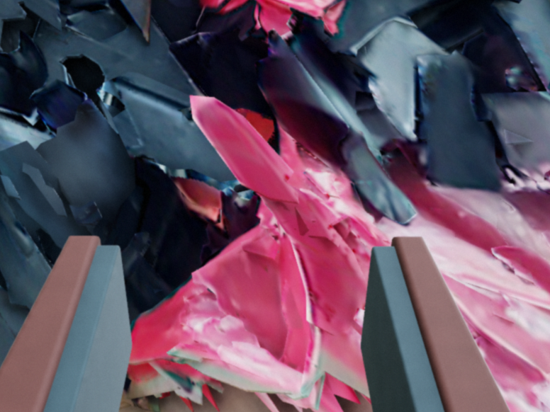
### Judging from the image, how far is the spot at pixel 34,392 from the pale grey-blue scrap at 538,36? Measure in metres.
0.287 m.

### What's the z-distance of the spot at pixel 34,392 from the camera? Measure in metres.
0.071 m.

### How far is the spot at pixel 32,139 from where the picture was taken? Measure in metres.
0.343 m.

